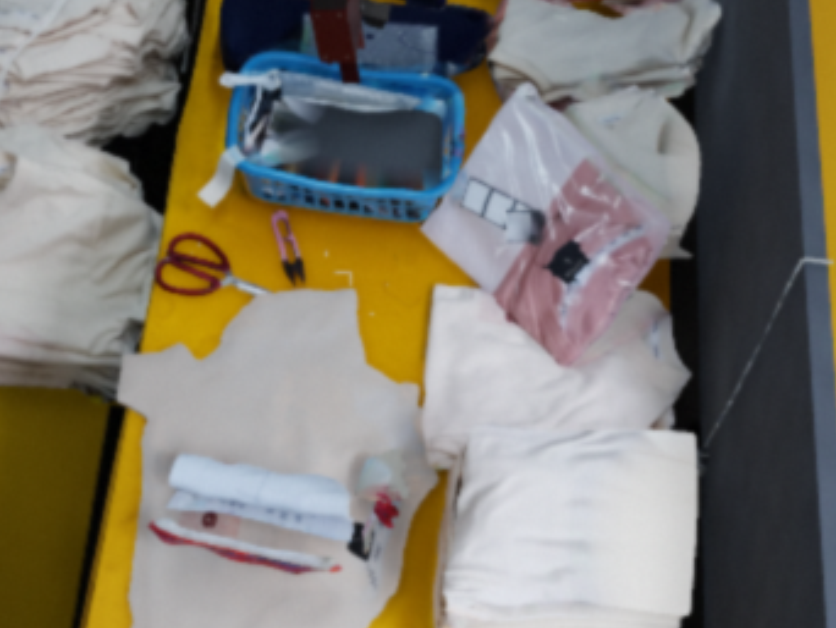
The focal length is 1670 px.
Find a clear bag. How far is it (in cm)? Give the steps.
Position in the image: (585, 218)
Endpoints: (483, 290), (605, 164)
Apparent span = sqrt((605 - 483)**2 + (290 - 164)**2) = 175 px
Physical span ~ 23.2 cm
Depth = focal length * physical span / apparent span = 1670 * 23.2 / 175 = 221.4 cm
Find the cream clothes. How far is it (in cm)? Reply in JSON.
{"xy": [553, 37], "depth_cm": 226.2}
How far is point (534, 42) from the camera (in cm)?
225.5
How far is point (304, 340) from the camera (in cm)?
206.0
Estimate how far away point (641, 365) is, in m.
2.089
